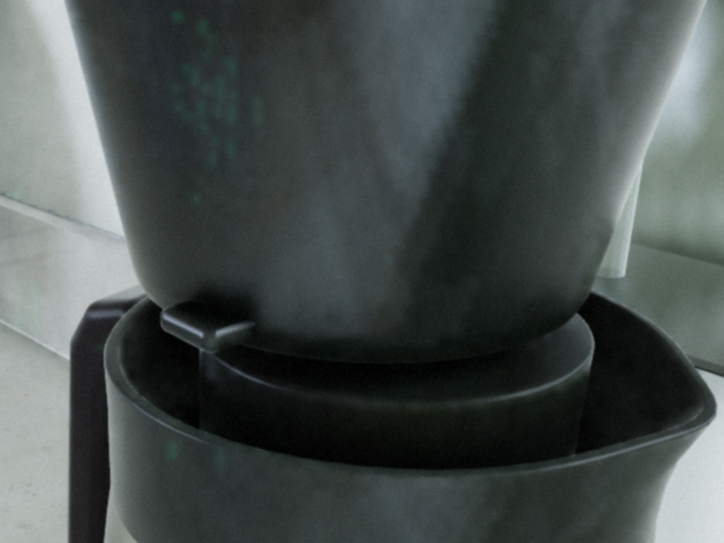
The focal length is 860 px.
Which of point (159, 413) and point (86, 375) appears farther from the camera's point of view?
point (86, 375)

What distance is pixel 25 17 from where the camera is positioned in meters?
0.640

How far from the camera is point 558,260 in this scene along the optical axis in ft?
0.527

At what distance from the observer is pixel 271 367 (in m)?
0.171

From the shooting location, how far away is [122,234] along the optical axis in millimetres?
618

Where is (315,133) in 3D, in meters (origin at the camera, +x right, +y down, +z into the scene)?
(-0.007, -0.022, 0.135)

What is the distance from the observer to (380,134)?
0.135m

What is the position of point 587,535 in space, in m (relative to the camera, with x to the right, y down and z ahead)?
(0.041, 0.048, 0.158)

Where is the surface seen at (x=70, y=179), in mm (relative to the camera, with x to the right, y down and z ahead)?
(-221, -70, 647)

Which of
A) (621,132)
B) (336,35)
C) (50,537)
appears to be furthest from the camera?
(50,537)

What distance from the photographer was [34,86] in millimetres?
652

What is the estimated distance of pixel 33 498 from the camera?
48.9 centimetres

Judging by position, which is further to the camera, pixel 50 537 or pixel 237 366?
pixel 50 537

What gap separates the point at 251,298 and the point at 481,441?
0.052m

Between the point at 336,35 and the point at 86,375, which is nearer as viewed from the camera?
the point at 336,35

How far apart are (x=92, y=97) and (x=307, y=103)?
0.054m

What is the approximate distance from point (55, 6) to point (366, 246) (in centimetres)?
54.9

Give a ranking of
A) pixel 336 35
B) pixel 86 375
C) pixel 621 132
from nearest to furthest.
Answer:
1. pixel 336 35
2. pixel 621 132
3. pixel 86 375

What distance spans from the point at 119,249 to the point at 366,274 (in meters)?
0.479

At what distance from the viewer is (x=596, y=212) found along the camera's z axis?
0.162m

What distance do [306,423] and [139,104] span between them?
0.217ft

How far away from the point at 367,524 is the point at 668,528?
0.145 meters

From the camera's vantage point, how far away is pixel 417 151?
0.448 ft
